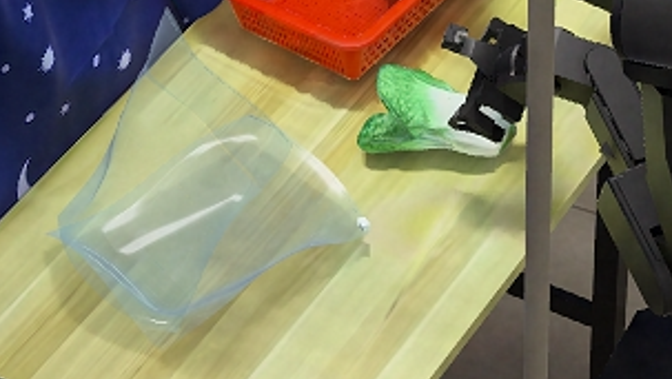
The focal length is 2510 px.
Q1. How far does the clear plastic bag at (147, 258) lie from the point of view of this shot? Round it. Don't use digits.
A1. Two hundred ninety-four centimetres.

Q2. How far does point (597, 287) lie from the point of view of this shot? Round it. Don't use digits.
A2. Three hundred sixty-nine centimetres.

Q3. How far does point (291, 357) lie from the point of view of this shot? Round it. Don't use digits.
A3. Two hundred ninety-six centimetres.

Q4. How far does point (435, 41) lie from the point of view of this shot? Round it. Don't use digits.
A4. Three hundred thirty-six centimetres.

Q5. How far does point (486, 54) lie from the point of view of this shot? Round it. Don't use digits.
A5. Three hundred one centimetres.

Q6. How far does point (38, 200) lie from the point of view of this shot? Round it. Don't use digits.
A6. Three hundred seventeen centimetres.

Q7. What's the 3D distance the clear plastic bag at (147, 258) to point (486, 54)? Round it. Don't use digits.
A7. Forty-seven centimetres.

Q8. Please tell me the depth of point (331, 167) as seen from the camera. Round it. Don't use digits.
A8. Three hundred nineteen centimetres.

